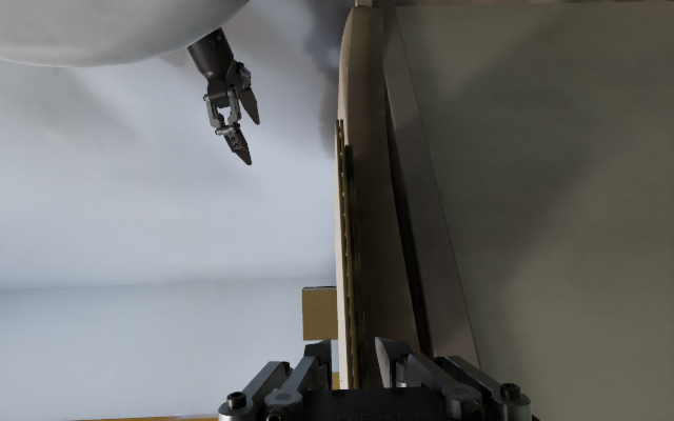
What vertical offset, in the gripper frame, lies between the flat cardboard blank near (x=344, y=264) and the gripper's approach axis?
Roughly 41 millimeters up.
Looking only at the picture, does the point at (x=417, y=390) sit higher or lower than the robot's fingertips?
In the picture, the point at (x=417, y=390) appears lower than the robot's fingertips.
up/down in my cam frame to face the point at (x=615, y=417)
It has to go down to point at the point at (x=615, y=417).
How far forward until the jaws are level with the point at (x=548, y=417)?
Approximately 63 millimeters.
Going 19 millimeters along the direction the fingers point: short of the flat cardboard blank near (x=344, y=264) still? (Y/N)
Y
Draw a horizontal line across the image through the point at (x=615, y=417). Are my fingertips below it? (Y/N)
N.
